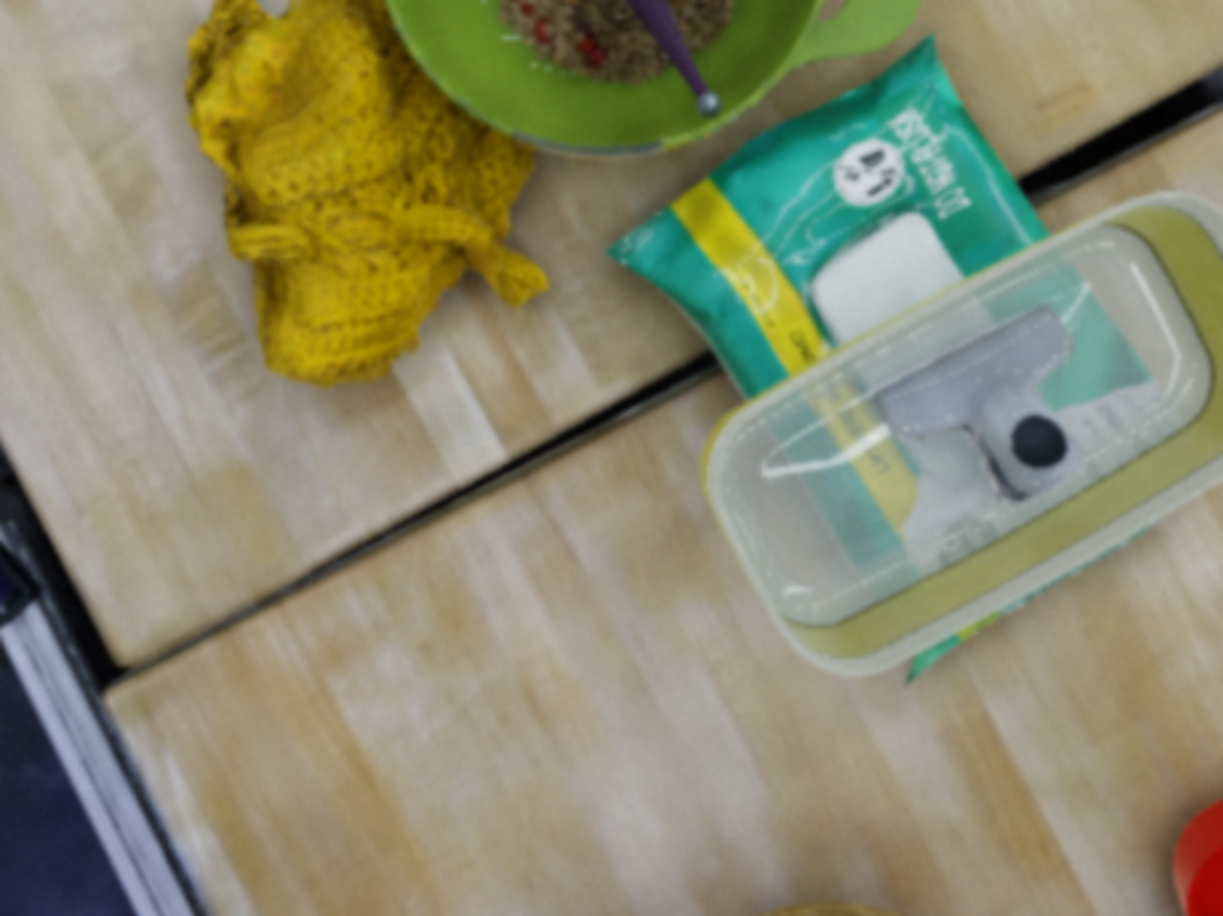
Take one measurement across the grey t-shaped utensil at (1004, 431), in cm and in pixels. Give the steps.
Physical span ≈ 7.0 cm
Edges: (959, 345), (1038, 496)
Apparent span = √((1038 − 959)² + (496 − 345)²) = 170 px
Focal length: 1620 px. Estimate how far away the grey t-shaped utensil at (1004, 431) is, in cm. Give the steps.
Depth = focal length × physical span ÷ apparent span = 1620 × 7.0 ÷ 170 = 66.7 cm
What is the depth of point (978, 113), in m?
0.744
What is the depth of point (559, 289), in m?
0.748
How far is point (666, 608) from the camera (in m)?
0.743
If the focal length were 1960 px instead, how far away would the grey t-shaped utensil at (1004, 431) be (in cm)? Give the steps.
Depth = focal length × physical span ÷ apparent span = 1960 × 7.0 ÷ 170 = 80.7 cm
